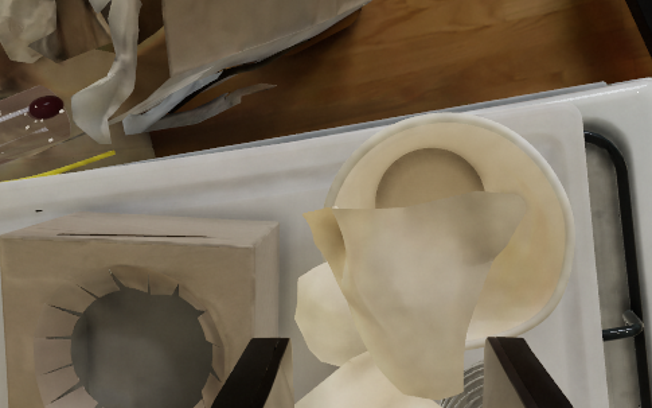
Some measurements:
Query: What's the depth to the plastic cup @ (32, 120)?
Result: approx. 0.529 metres
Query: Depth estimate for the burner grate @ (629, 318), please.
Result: approx. 0.367 metres
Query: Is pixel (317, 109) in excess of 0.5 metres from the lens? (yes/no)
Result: yes
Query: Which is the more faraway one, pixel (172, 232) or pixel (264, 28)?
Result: pixel (264, 28)
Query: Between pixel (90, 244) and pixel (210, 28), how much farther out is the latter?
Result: approx. 0.210 metres
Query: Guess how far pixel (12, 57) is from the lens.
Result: approx. 0.591 metres
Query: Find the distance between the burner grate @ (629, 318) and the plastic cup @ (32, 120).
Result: approx. 0.456 metres
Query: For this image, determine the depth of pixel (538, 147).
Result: approx. 0.334 metres
